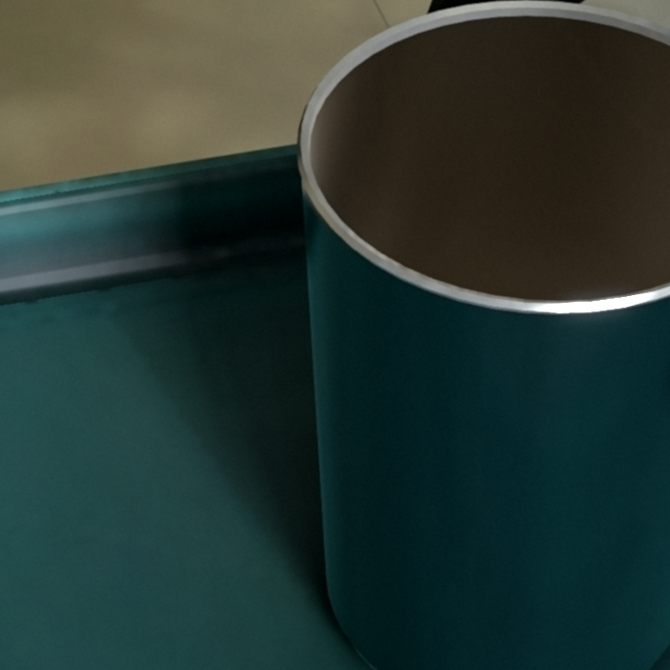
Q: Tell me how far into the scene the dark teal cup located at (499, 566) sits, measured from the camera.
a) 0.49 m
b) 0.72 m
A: a
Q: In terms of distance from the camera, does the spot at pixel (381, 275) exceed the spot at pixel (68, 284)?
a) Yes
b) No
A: b
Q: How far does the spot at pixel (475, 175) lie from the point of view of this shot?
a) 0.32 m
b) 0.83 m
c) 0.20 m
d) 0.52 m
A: d
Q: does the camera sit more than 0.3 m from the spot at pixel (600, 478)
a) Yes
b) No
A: a
